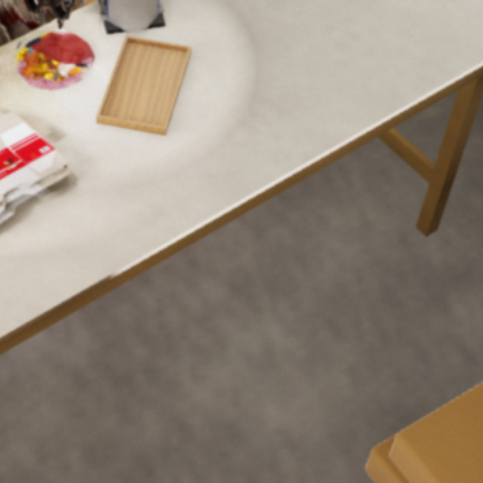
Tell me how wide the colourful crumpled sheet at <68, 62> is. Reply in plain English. 0.7 ft, roughly.
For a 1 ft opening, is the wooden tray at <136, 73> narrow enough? yes
